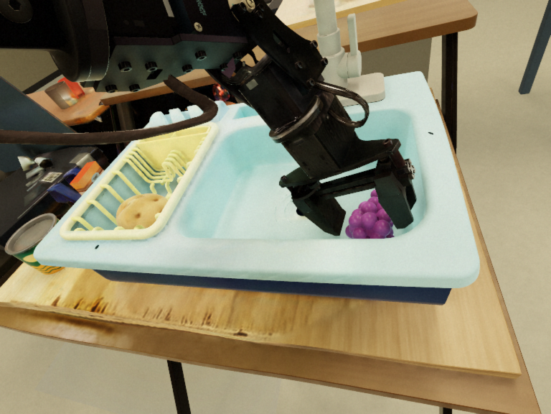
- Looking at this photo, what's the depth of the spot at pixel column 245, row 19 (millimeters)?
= 138
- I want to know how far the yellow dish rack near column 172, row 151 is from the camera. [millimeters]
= 362
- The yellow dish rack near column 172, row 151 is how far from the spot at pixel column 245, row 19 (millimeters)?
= 253
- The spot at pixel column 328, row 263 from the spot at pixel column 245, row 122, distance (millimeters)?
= 228
